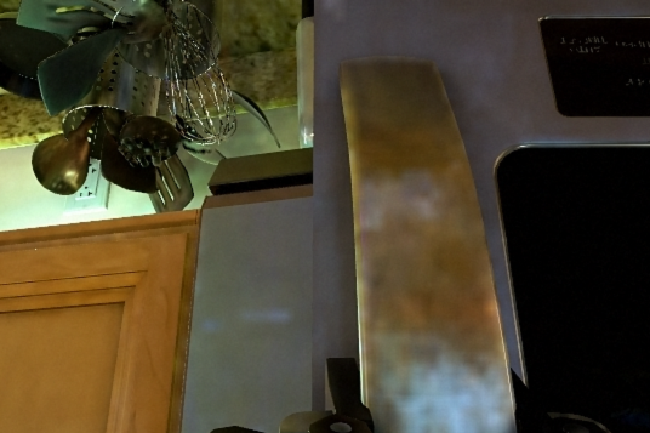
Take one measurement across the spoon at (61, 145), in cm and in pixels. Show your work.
True span ≈ 6.3 cm
Edge pixels: (42, 140), (89, 152)
Apparent span = sqrt((89 - 42)^2 + (152 - 140)^2) = 49 px
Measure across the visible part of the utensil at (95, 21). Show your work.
True span ≈ 17.8 cm
Edge pixels: (15, 21), (173, 21)
Apparent span = 173 - 15 = 158 px
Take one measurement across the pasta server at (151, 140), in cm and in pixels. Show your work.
True span ≈ 7.8 cm
Edge pixels: (120, 138), (180, 142)
Apparent span = sqrt((180 - 120)^2 + (142 - 138)^2) = 60 px
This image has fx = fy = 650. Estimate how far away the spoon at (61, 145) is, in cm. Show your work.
Distance = focal length * true span / apparent span = 650 * 6.3 / 49 = 83.6 cm
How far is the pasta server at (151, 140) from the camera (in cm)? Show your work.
Distance = focal length * true span / apparent span = 650 * 7.8 / 60 = 84.5 cm
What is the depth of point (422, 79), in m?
0.223
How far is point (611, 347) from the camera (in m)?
0.188
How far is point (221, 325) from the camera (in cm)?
35.0
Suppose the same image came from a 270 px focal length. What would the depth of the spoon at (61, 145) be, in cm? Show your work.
Distance = focal length * true span / apparent span = 270 * 6.3 / 49 = 34.7 cm
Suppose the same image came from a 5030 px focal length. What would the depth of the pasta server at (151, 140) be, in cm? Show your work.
Distance = focal length * true span / apparent span = 5030 * 7.8 / 60 = 653.9 cm
